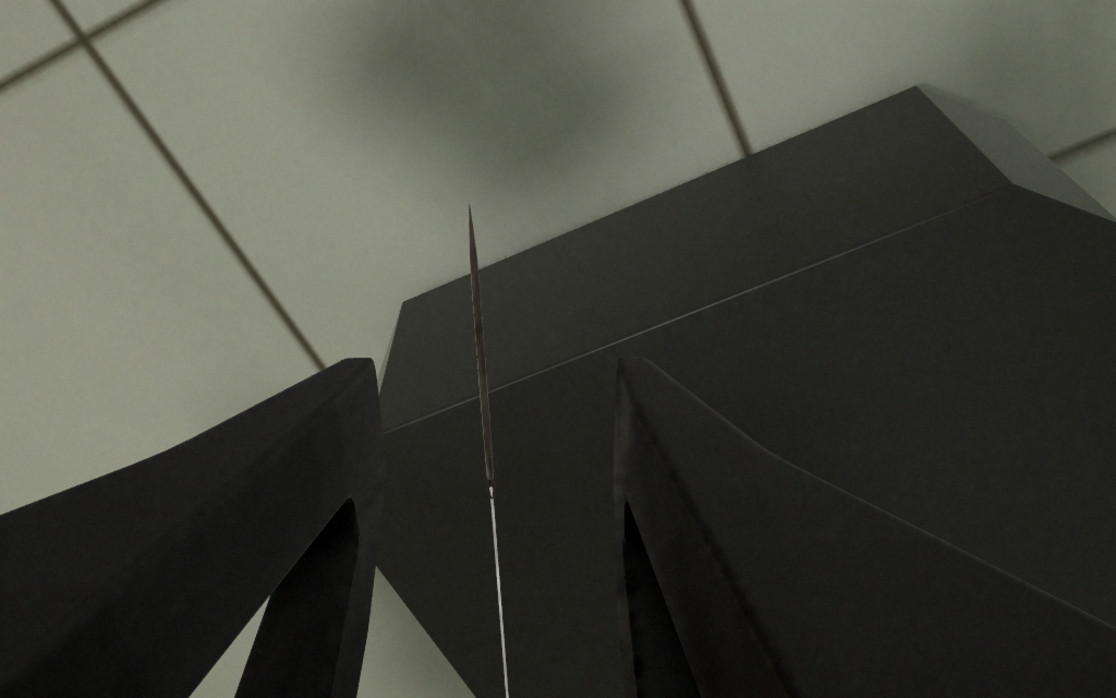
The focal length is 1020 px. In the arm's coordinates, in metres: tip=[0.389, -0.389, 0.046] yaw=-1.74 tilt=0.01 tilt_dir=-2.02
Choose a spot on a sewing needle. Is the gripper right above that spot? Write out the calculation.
Sewing needle: at (474, 264)
Where the gripper would land: (502, 351)
Offset right in the picture ≈ -0.003 m
Offset up in the picture ≈ 0.012 m
Picture right, in the arm's axes = (cos(yaw), sin(yaw)) = (cos(-1.74), sin(-1.74)) = (-0.168, -0.986)
Picture up, in the arm's axes = (-sin(yaw), cos(yaw)) = (0.986, -0.168)
Move = offset right · picture right + offset up · picture up = -0.003 · (-0.168, -0.986) + 0.012 · (0.986, -0.168) = (0.012, 0.001) m
New position = tip + move = (0.389, -0.389) + (0.012, 0.001) = (0.401, -0.388) m
Distance to move = √(0.012² + 0.001²) = 0.012 m
Lined up (within 0.02 m)? 0.012 < 0.02, so yes
